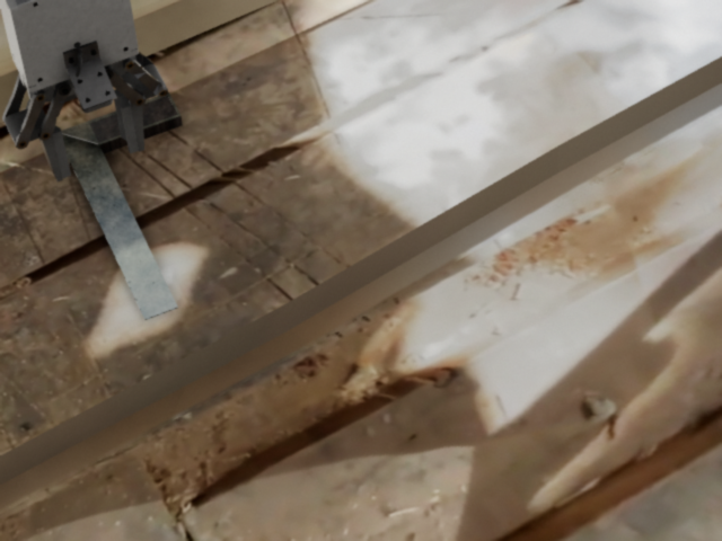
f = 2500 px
Any idea how far pixel [100, 20] is from pixel [130, 274] (meters)? Round it. Answer in JSON.
Answer:
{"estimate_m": 0.2}
Estimate the distance from the camera to the try square located at [146, 292]. In meters, please. Round it. Answer in JSON.
Answer:
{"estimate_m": 1.9}
Not the pixel distance, the real one: how far is pixel [8, 99] from the try square located at [146, 292] (meters)? Round it. Answer in JSON.
Answer:
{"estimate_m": 0.2}
Give me the depth of pixel [87, 184]. In meters, please. Round it. Answer in JSON.
Answer:
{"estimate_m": 2.0}
From this vantage point, how far off is pixel [129, 131] (meters)? Round it. Answer in JSON.
Answer:
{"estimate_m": 2.0}
Estimate the camera's range to pixel [100, 20]. In meters, please. Round it. Answer in JSON.
Answer:
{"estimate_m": 1.9}
distance from camera to pixel [143, 42] (meters)? Round it. Answer in JSON.
Answer:
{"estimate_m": 2.0}
I want to know how far pixel [8, 99] is from the camera. In meters, please. Round it. Answer in JSON.
Answer:
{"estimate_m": 2.0}
